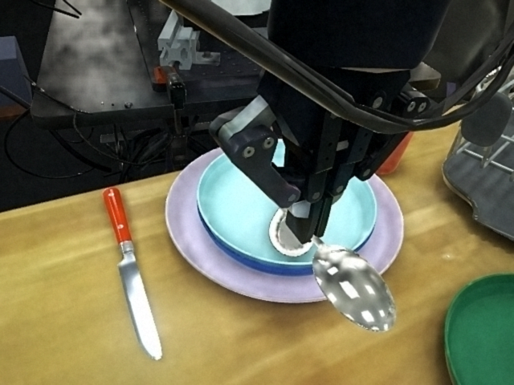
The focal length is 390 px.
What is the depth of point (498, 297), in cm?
35.3
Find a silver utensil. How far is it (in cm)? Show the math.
Pixel: (344, 277)
Edges: (317, 250), (392, 325)
Span in pixels = √((392 − 317)² + (325 − 250)²) = 106 px
True span ≈ 5.9 cm
Depth = focal length × true span / span in pixels = 390 × 5.9 / 106 = 21.7 cm
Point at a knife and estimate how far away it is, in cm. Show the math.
Pixel: (138, 307)
Edges: (120, 277), (139, 272)
Span in pixels = √((139 − 120)² + (277 − 272)²) = 20 px
True span ≈ 1.7 cm
Depth = focal length × true span / span in pixels = 390 × 1.7 / 20 = 33.1 cm
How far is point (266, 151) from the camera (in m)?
0.176
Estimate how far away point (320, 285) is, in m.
0.222
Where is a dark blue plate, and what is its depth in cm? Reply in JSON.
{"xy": [277, 271], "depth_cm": 34.4}
